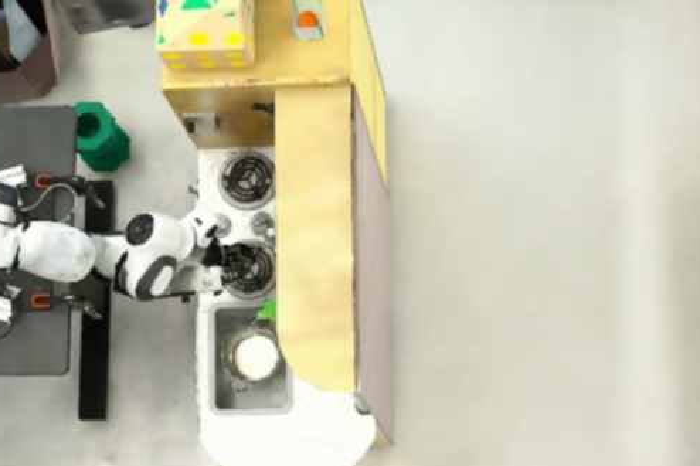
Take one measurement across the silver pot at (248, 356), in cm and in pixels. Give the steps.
Actual size ≈ 13.6 cm
Edge pixels: (240, 326), (263, 380)
Apparent size = √((263 − 240)² + (380 − 326)²) = 59 px
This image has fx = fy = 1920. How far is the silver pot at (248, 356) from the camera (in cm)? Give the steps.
Depth = focal length × actual size / apparent size = 1920 × 13.6 / 59 = 442.6 cm
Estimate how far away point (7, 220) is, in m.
3.626
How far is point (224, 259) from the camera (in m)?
3.957
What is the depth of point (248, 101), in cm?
394.8
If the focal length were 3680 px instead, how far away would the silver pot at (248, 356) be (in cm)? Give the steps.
Depth = focal length × actual size / apparent size = 3680 × 13.6 / 59 = 848.3 cm
